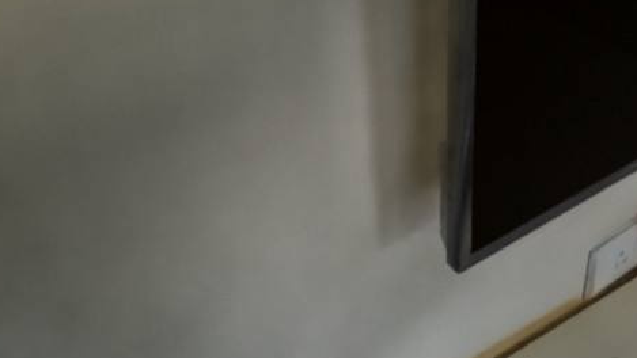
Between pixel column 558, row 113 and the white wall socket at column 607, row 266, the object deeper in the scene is the white wall socket at column 607, row 266.
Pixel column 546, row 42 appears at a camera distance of 76.2 cm.
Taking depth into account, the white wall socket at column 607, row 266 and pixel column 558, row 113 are 46.8 cm apart.
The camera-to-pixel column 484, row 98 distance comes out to 75.2 cm.
